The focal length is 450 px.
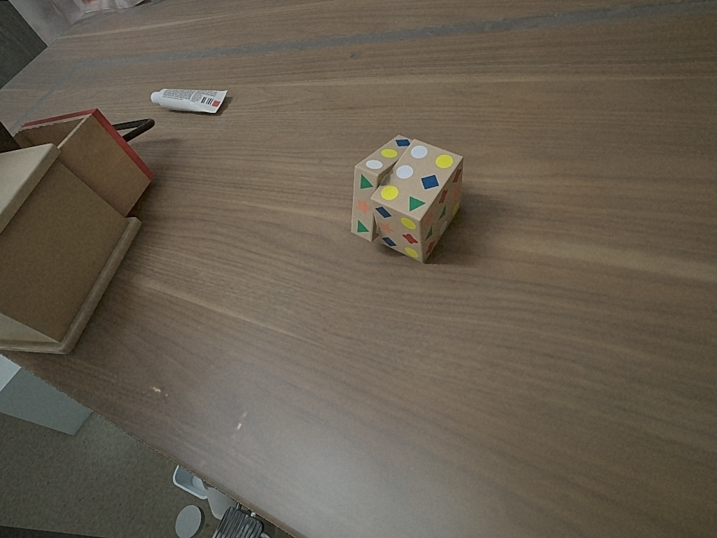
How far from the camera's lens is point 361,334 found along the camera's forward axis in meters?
0.311

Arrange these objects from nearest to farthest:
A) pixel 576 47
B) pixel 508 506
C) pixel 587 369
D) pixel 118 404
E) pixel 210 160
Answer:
pixel 508 506
pixel 587 369
pixel 118 404
pixel 576 47
pixel 210 160

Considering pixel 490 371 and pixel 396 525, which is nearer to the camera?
pixel 396 525

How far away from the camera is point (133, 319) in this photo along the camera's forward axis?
1.308 feet

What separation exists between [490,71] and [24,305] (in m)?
0.452

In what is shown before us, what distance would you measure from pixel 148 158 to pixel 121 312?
22.6cm

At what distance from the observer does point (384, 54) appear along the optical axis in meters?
0.498

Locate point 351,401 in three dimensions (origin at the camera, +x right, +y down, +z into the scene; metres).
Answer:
(-0.005, 0.083, 0.286)

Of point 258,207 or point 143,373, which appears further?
point 258,207

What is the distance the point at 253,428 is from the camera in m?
0.299

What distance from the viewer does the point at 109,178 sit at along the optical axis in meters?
0.458

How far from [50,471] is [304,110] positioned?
155.9 cm

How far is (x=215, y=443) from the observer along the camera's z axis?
303 mm

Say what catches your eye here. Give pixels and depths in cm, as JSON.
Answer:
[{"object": "white tube", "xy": [186, 98], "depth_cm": 56.4}, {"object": "wooden puzzle cube", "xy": [425, 183], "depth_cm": 28.8}]

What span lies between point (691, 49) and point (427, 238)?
264 millimetres

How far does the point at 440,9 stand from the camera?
0.509 metres

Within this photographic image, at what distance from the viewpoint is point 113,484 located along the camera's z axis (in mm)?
1339

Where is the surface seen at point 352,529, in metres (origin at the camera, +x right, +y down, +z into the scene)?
(-0.003, 0.141, 0.245)
